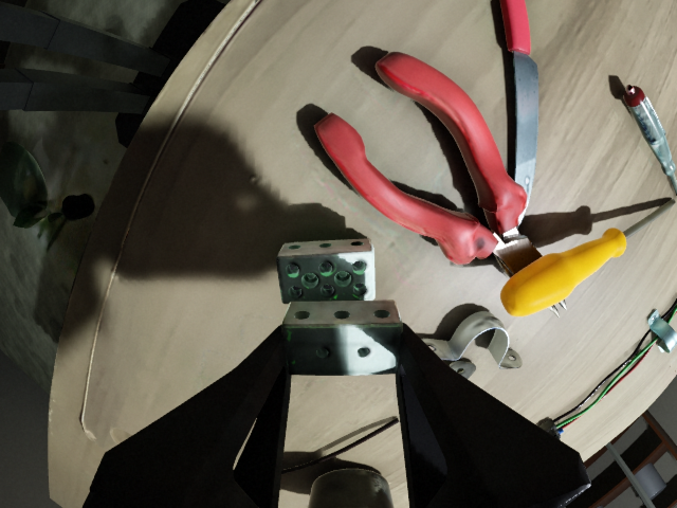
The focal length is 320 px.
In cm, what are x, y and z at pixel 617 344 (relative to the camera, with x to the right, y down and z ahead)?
(22.2, 7.2, 17.6)

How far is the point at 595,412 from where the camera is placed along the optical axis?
0.666 ft

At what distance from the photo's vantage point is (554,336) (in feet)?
0.560

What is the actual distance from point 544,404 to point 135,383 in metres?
0.314

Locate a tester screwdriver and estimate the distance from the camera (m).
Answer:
[644,105], 0.103 m

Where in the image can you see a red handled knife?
(527,118)

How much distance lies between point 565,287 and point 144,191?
8.21 inches

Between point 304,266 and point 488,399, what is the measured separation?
0.268 ft

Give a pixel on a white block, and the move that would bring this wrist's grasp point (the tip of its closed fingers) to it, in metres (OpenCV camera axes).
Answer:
[304, 326], offset (-0.012, -0.007, -0.015)

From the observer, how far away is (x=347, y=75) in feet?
0.408

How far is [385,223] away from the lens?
147 mm

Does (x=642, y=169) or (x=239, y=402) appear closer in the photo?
(x=239, y=402)

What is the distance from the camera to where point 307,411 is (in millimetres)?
190

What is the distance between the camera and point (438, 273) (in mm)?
156

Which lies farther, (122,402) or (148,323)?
(122,402)

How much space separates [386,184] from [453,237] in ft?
0.116

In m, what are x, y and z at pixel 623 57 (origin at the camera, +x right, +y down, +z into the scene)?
(0.172, -0.118, 0.108)

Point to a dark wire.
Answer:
(308, 464)

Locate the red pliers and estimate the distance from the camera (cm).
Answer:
[430,85], 10.6 cm

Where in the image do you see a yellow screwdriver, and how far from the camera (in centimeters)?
[557,273], 11.6 centimeters

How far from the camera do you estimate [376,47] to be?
119 mm

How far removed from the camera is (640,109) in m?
0.106
